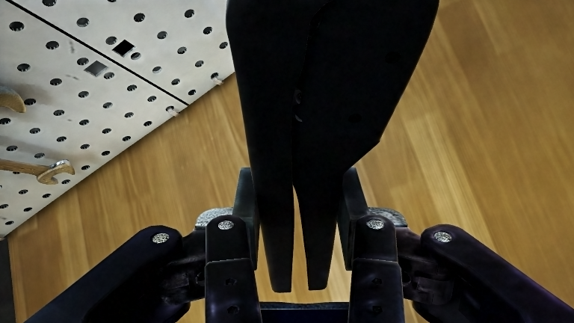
**Hey, is the small wrench at (39, 170) within 600 millimeters of your fingertips right now?**
yes

**Hey, is the spot at (552, 252) within 400 millimeters of your fingertips right now?**
yes

**Hey, is the large wrench at (5, 100) within 490 millimeters of your fingertips right now?**
yes

**Hey, is the spot at (501, 132) within 510 millimeters of your fingertips right now?**
yes

**Hey, is the spot at (516, 232) within 130 millimeters of your fingertips right now?**
no

